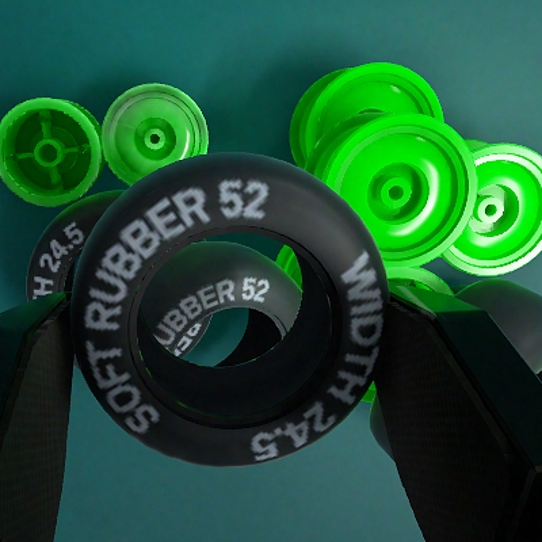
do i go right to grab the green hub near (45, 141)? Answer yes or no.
no

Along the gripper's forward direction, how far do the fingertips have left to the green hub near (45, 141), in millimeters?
Something like 55 millimeters.

